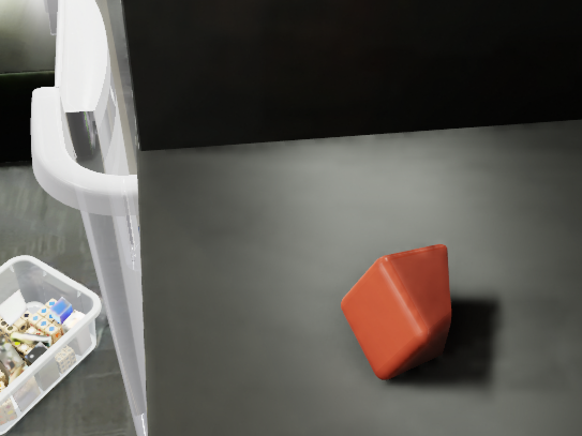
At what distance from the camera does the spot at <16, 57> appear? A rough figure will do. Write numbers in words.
two hundred two centimetres

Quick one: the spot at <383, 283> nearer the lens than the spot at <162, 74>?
yes

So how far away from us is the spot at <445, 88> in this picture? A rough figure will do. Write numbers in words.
twenty-seven centimetres

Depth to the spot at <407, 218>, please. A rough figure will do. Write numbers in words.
twenty-five centimetres

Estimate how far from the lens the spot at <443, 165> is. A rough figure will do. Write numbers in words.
twenty-seven centimetres

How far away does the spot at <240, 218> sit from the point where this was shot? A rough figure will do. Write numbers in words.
twenty-five centimetres

